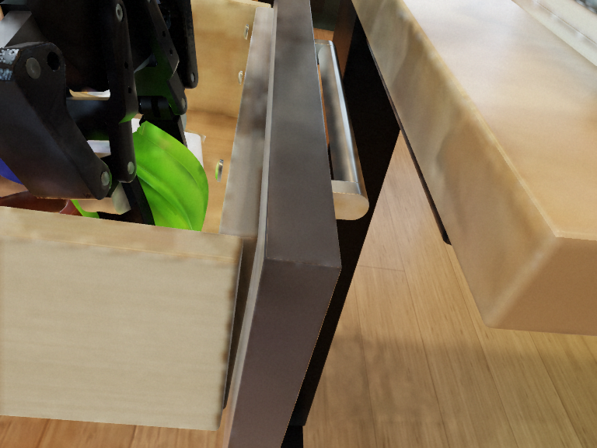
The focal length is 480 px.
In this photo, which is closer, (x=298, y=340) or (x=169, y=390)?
(x=298, y=340)

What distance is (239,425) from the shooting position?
165 mm

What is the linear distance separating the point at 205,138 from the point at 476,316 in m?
0.944

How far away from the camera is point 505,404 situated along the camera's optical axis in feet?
3.112

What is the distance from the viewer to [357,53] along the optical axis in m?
0.323

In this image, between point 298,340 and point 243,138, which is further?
point 243,138

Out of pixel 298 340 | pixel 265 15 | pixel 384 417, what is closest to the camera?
pixel 298 340

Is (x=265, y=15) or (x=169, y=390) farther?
(x=265, y=15)

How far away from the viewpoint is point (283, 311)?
127 mm

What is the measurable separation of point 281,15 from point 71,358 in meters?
0.191

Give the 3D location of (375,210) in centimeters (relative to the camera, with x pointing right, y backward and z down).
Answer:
(22.0, -136.8, -3.9)

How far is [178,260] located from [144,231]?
0.048ft

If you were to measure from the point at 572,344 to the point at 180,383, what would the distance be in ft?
3.825

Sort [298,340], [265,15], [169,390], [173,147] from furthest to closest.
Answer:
1. [265,15]
2. [173,147]
3. [169,390]
4. [298,340]

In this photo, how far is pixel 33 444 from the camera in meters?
0.738

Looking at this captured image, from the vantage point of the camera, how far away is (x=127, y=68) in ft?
0.591

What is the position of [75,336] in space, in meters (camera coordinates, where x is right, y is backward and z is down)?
(-0.076, -0.164, 0.038)

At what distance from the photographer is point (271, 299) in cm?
12.3

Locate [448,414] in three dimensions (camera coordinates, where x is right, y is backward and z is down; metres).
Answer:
(0.283, -0.909, 0.360)

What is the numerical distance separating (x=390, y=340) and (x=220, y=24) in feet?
2.687

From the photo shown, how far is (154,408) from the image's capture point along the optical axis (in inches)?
7.62

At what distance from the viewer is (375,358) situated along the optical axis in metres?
0.976

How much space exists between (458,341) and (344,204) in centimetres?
95.7
